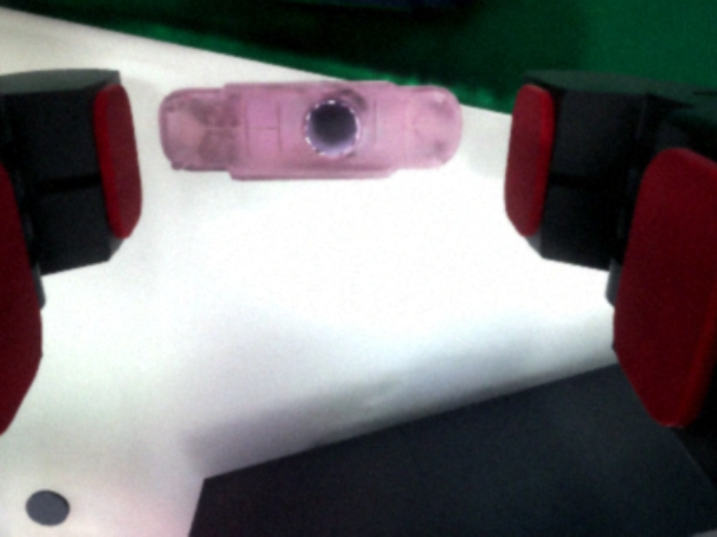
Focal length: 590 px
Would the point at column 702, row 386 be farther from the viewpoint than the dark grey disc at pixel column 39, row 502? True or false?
false
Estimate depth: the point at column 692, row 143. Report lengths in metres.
approximately 0.079 metres
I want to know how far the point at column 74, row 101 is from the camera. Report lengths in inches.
approximately 4.7 inches
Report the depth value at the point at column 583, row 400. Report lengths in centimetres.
approximately 19.7 centimetres
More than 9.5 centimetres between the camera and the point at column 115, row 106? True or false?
true
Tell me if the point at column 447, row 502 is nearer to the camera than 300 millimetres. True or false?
true
